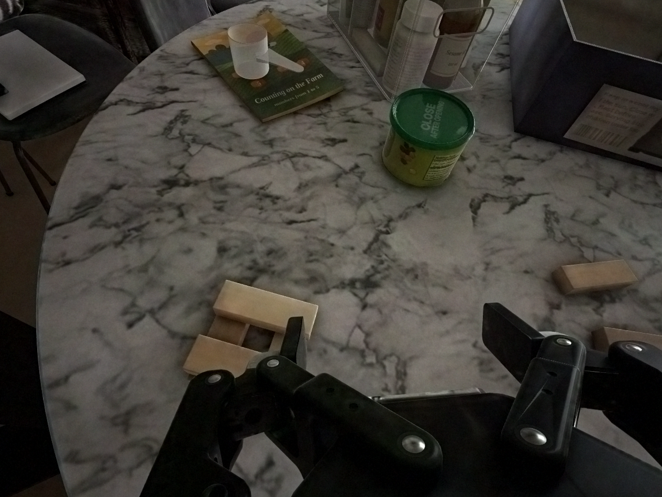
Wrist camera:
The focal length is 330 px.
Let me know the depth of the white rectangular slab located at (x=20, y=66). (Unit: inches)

32.1 in.

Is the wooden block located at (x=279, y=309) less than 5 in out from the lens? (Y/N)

N.

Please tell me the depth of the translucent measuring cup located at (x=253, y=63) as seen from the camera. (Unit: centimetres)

41.3 cm.

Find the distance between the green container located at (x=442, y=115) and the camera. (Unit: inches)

13.5 in.

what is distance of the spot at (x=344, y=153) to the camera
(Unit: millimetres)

394 mm.

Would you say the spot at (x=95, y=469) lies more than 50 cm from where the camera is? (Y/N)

N.

